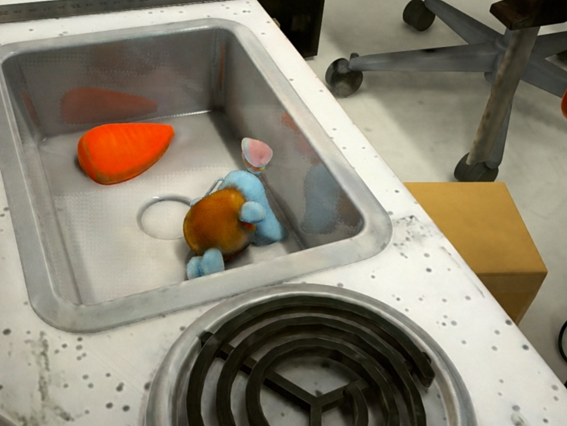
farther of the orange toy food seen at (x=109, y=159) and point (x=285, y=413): orange toy food seen at (x=109, y=159)
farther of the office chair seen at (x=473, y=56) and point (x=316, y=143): office chair seen at (x=473, y=56)
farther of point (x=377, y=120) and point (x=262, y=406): point (x=377, y=120)
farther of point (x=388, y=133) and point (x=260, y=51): point (x=388, y=133)
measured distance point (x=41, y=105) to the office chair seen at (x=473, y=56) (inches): 43
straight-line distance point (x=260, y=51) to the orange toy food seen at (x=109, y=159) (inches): 5
